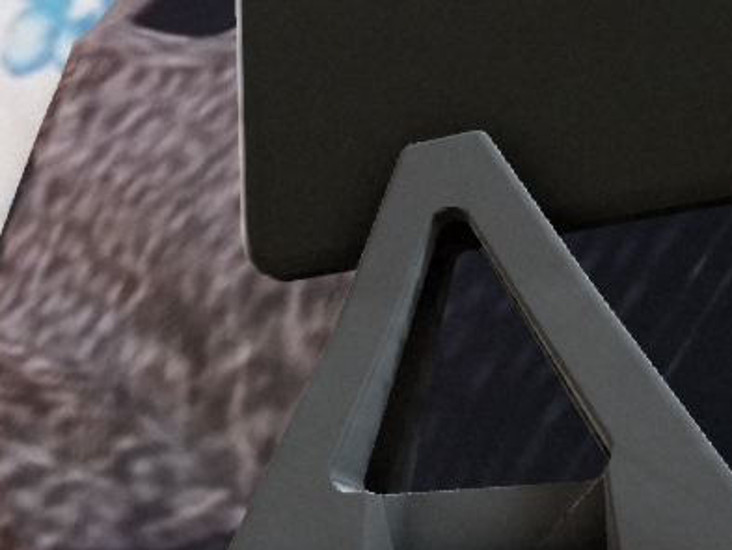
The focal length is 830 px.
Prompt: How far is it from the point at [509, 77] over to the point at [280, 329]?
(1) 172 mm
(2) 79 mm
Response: (1) 172 mm

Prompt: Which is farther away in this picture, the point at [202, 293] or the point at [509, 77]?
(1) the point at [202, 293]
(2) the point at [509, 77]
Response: (1) the point at [202, 293]

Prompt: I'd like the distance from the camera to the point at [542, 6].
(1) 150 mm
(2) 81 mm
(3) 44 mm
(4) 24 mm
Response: (1) 150 mm

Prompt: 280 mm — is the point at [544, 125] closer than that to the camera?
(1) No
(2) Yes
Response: (2) Yes

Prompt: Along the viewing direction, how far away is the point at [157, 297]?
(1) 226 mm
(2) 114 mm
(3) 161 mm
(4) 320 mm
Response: (4) 320 mm

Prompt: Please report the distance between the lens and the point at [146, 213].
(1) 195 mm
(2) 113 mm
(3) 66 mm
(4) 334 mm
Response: (4) 334 mm

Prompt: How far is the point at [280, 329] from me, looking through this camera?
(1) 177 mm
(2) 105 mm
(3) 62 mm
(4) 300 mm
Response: (4) 300 mm

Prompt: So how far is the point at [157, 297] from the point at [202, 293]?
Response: 20 mm

